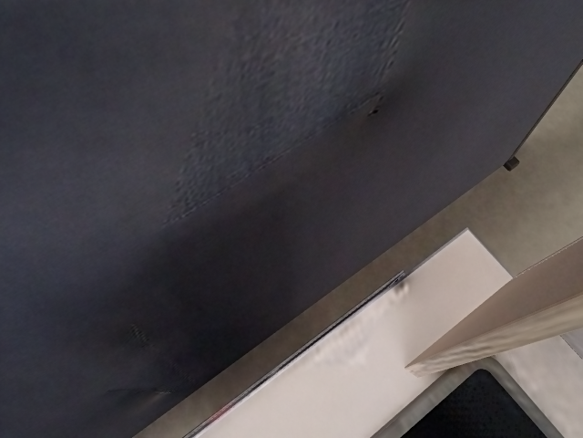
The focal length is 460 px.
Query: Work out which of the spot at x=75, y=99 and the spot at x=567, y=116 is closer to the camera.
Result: the spot at x=75, y=99
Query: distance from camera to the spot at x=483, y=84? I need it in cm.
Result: about 56.5 centimetres
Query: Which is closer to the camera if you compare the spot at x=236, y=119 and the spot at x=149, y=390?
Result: the spot at x=236, y=119
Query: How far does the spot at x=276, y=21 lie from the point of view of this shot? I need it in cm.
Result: about 26.7 centimetres
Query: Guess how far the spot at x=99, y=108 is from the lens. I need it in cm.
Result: about 23.5 centimetres
